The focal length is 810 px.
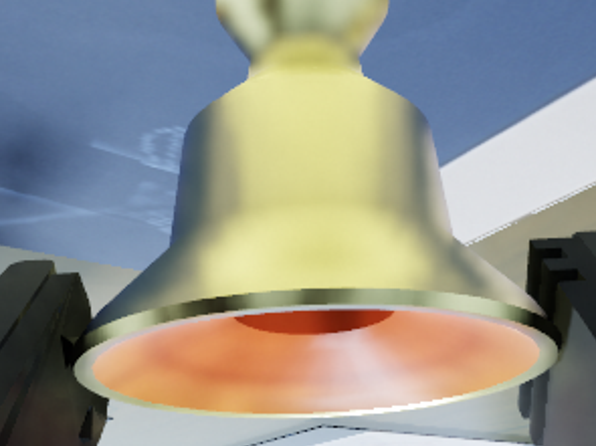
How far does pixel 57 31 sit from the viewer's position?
177 mm

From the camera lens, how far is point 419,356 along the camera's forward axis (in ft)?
0.215

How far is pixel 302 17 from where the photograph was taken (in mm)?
66

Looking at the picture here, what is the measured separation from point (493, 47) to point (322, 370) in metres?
0.137

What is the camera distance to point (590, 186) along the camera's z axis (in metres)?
0.256

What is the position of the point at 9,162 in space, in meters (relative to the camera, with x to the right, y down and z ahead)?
(-0.080, -0.016, 0.228)

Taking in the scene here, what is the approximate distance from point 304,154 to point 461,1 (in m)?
0.131

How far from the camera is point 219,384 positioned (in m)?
0.069

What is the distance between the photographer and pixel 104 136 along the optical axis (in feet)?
0.712

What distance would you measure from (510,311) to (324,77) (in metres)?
0.021

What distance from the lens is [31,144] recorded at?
0.720 feet

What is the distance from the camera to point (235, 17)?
0.226 feet

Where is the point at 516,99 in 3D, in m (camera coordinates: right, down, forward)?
(0.056, -0.031, 0.208)

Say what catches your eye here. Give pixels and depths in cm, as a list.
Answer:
- brass candle holder [269,188]: 5.3 cm

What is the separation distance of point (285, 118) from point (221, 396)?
2.7cm
